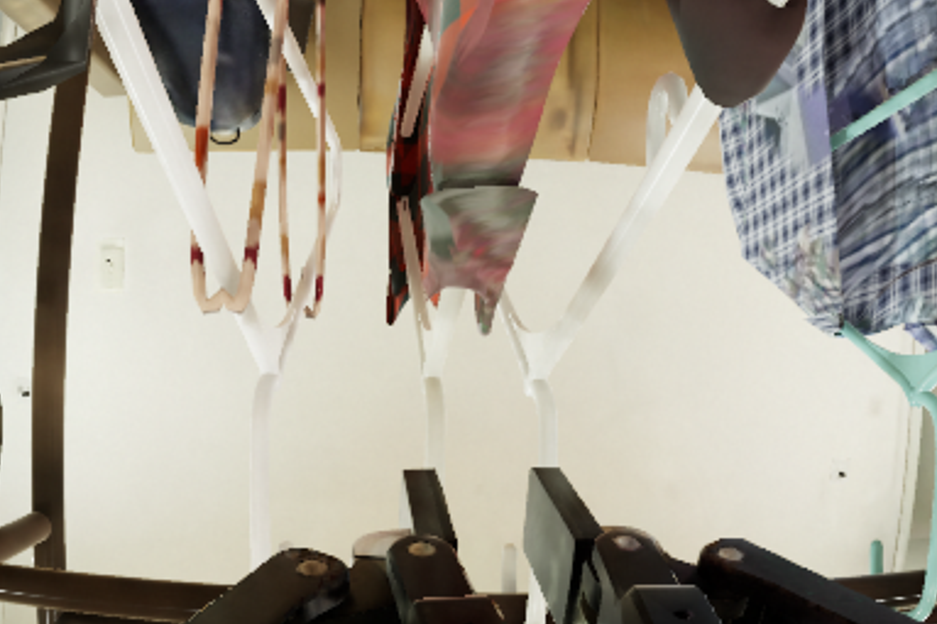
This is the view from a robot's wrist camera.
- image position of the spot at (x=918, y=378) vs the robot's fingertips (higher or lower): higher
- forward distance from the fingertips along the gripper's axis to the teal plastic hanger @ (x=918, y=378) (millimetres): 88
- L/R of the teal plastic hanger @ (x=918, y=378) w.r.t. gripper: right
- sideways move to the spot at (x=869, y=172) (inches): right 9.6
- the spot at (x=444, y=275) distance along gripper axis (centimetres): 1.6
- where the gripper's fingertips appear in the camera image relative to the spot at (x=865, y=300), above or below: below
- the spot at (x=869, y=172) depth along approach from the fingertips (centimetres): 17.4
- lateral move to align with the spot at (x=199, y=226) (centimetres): left 6.5
